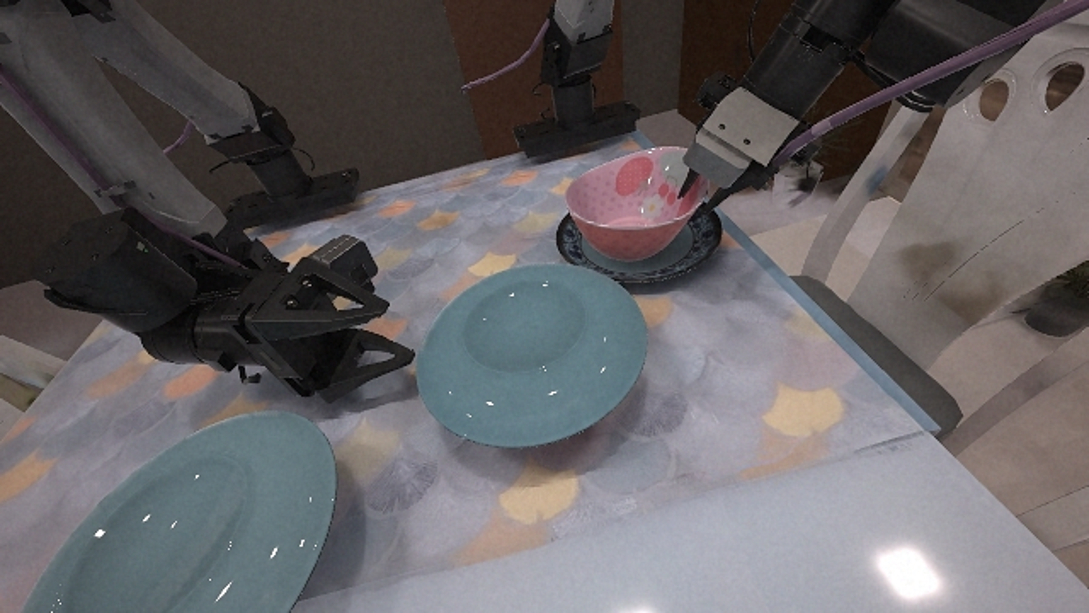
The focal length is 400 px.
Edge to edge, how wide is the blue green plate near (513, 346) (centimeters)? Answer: 17.2
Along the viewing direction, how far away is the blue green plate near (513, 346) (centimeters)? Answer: 28.6
